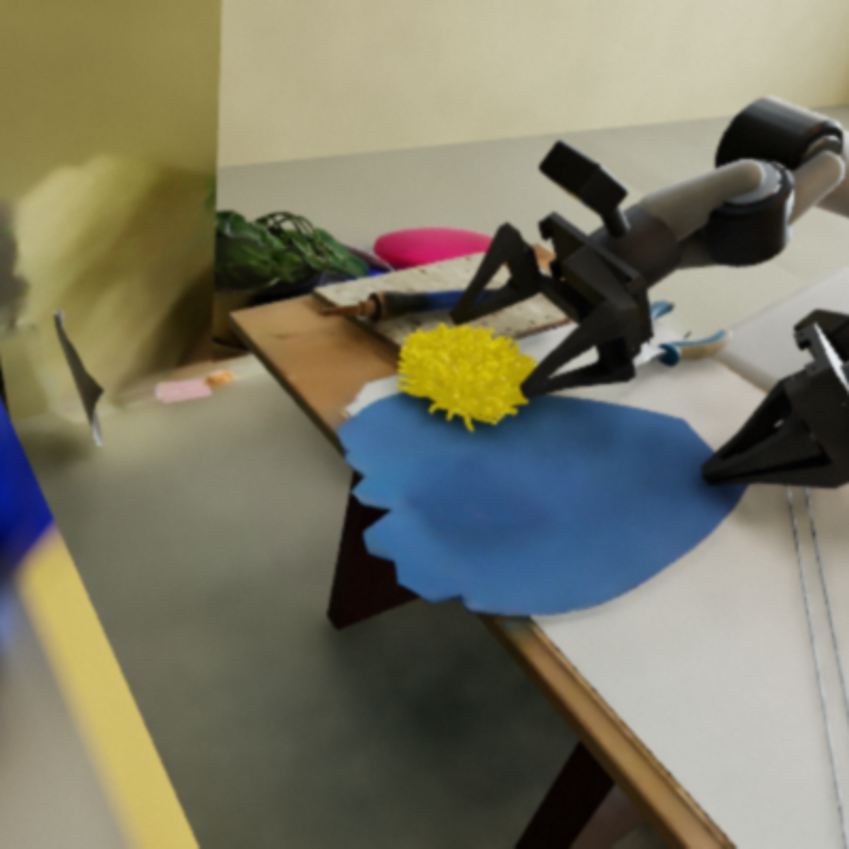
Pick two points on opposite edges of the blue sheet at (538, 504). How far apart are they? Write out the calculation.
Real size ≈ 24.6 cm
Opposite edges: (358, 502), (733, 508)
Apparent size = √((733 − 358)² + (508 − 502)²) = 375 px
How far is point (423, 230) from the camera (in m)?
1.386
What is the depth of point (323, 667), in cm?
73.7
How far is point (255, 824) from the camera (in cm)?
62.0
